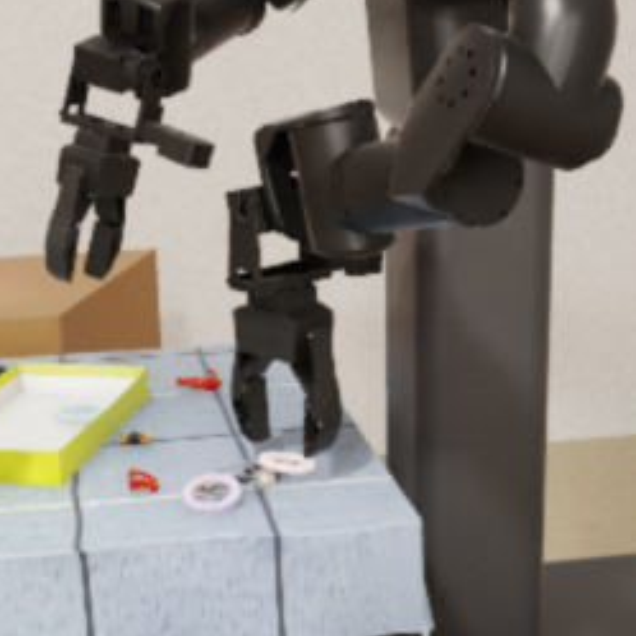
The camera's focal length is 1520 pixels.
Question: Compare the depth of the spot at pixel (x=1, y=524) and the shallow rectangular box near (x=24, y=440); which is closer to the camera?
a. the spot at pixel (x=1, y=524)
b. the shallow rectangular box near (x=24, y=440)
Answer: a

Question: Of the two, the spot at pixel (x=473, y=47) and the spot at pixel (x=77, y=266), which one is farther back?
a. the spot at pixel (x=473, y=47)
b. the spot at pixel (x=77, y=266)
Answer: b

Question: Of the spot at pixel (x=8, y=274) and the spot at pixel (x=573, y=596), is the latter farther from the camera?
a. No
b. Yes
Answer: a

Question: What distance separates the shallow rectangular box near (x=24, y=440) from the spot at pixel (x=141, y=330)?
a. 1.84 metres
b. 1.04 metres
Answer: b

Question: In this image, which is closer: the spot at pixel (x=463, y=77) or the spot at pixel (x=141, y=330)?
a. the spot at pixel (x=141, y=330)
b. the spot at pixel (x=463, y=77)
Answer: b

